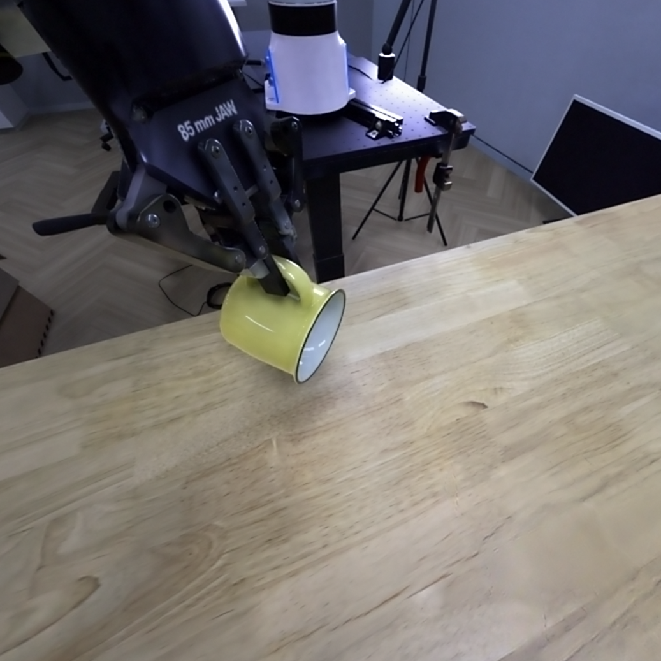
Q1. The yellow mug at <290, 336> vs point <203, 519>, which is nearer the lens?
A1. the yellow mug at <290, 336>

Q2. Next, the distance between the yellow mug at <290, 336> and point <119, 275>. Round it. Write numbers in words.
A2. one hundred sixty-three centimetres

Q3. distance point <203, 519> and point <211, 455>
Round it. Write numbers in words.
A3. five centimetres

Q4. What distance is point <540, 624> from the camera at? Round it. Write numbers in words.
A4. twenty-one centimetres

Q5. Could you tell me how far apart point <540, 624> and point <474, 586> really are? Round it. Write numbers in words.
A5. five centimetres

Q6. Which is further into the scene, point <474, 586> or point <211, 455>?
A6. point <211, 455>

Q7. Tell me how far into the scene point <119, 275> sits, measured from the camera. Round it. Write numbers in words.
A7. one hundred forty-eight centimetres

Q8. Find out if point <530, 466> is farther than 59 centimetres from the camera
A8. nope

